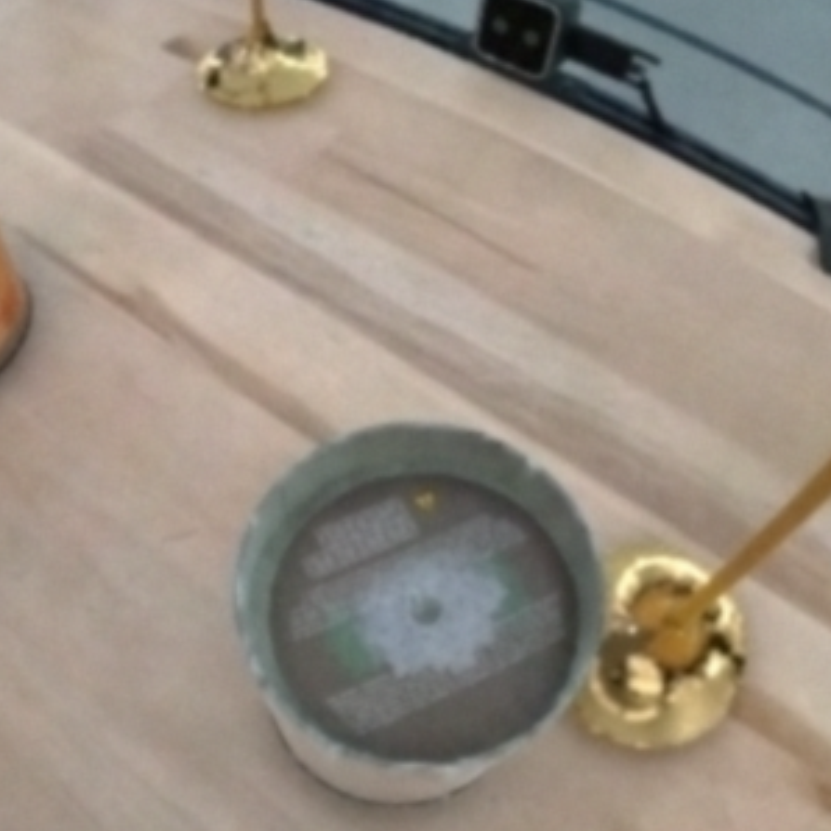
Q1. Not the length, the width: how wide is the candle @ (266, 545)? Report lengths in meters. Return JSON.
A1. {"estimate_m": 0.078}

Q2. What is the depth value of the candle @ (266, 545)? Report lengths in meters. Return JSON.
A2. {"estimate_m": 0.180}

